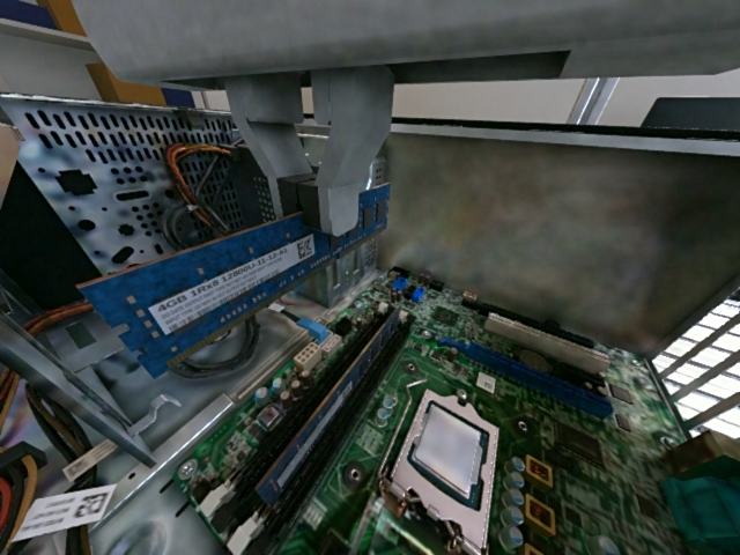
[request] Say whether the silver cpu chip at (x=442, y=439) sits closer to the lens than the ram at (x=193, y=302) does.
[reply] No
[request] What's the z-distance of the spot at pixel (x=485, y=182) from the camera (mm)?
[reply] ~196 millimetres
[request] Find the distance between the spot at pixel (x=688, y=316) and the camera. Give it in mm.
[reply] ~168 millimetres
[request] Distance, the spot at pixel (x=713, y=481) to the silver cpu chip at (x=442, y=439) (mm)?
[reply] ~122 millimetres
